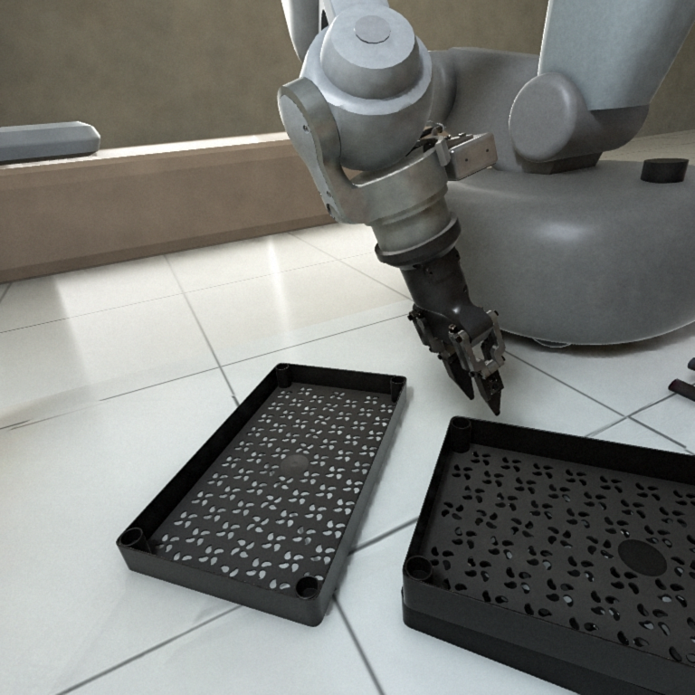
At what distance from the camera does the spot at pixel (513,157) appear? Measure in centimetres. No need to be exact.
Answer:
88 centimeters
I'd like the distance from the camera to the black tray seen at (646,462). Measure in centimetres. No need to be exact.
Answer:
45 centimeters
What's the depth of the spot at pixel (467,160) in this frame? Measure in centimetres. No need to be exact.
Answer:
34 centimeters
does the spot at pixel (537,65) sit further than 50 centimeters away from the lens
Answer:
yes
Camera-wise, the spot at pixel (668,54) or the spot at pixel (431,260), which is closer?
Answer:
the spot at pixel (431,260)
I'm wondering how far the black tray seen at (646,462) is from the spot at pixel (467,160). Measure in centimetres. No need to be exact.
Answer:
35 centimeters
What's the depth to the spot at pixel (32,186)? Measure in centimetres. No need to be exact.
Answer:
128 centimeters
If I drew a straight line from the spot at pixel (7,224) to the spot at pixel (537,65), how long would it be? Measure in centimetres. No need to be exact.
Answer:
142 centimeters
